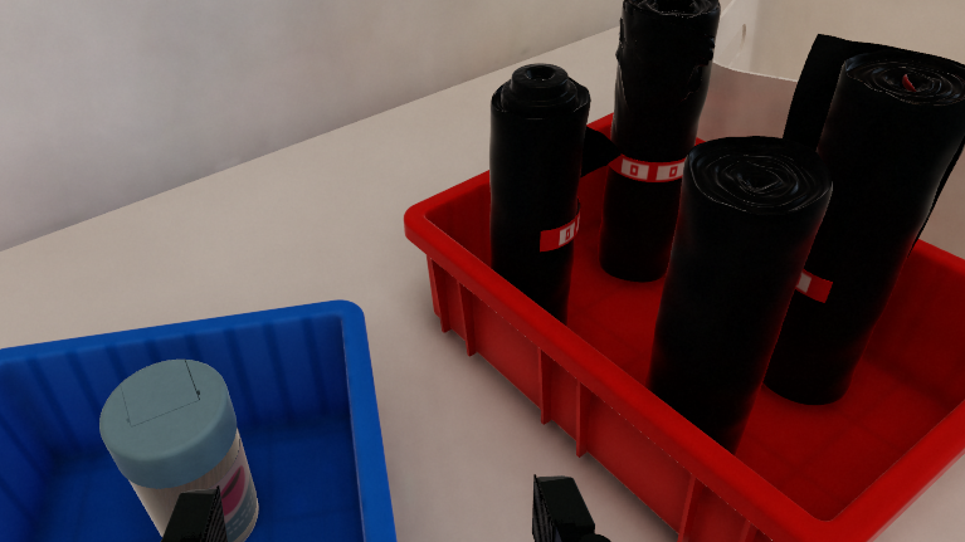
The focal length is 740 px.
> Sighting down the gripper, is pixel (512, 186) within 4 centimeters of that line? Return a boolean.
False
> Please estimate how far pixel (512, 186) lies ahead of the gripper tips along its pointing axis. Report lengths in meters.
0.171 meters
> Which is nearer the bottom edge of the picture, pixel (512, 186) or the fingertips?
The fingertips
